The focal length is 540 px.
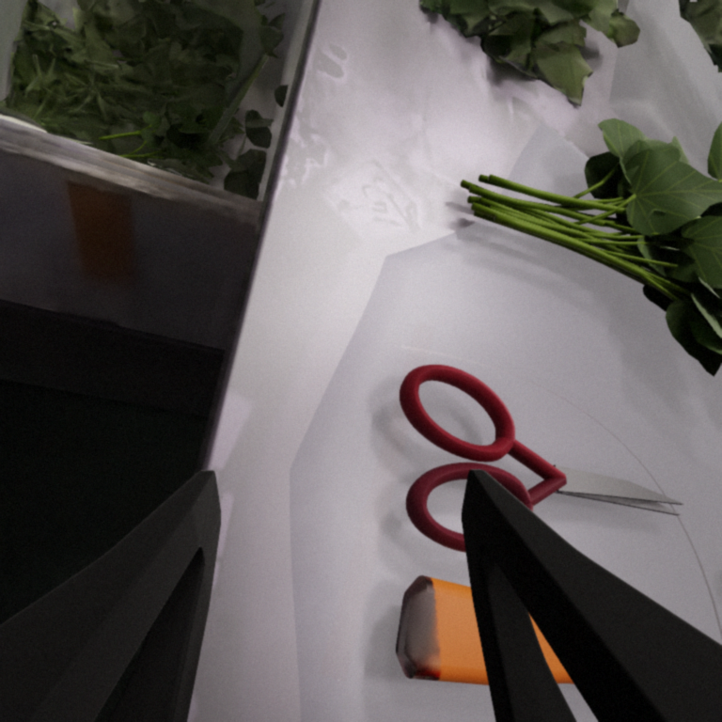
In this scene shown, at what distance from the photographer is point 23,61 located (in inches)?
30.70

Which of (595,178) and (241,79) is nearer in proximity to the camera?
(241,79)

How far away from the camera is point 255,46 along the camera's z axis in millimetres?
317

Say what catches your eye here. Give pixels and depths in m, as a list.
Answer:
- red scissors (555, 478): 0.297 m

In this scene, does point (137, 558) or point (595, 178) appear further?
point (595, 178)

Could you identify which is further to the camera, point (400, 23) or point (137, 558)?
point (400, 23)

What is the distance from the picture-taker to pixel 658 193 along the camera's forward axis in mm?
397

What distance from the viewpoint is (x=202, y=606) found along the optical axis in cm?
9.9

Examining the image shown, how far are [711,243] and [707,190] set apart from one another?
0.161ft

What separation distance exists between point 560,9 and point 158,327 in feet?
1.950

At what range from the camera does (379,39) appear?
0.420 metres

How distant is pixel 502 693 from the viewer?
0.297ft

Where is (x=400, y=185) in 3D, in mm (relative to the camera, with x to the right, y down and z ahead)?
(27, -120, 367)

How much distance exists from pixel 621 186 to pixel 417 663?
357mm

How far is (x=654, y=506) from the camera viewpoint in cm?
32.6

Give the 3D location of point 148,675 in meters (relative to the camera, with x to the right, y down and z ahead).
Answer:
(-0.035, 0.052, 0.088)

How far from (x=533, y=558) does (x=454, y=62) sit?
464 mm

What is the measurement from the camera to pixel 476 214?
1.190 ft
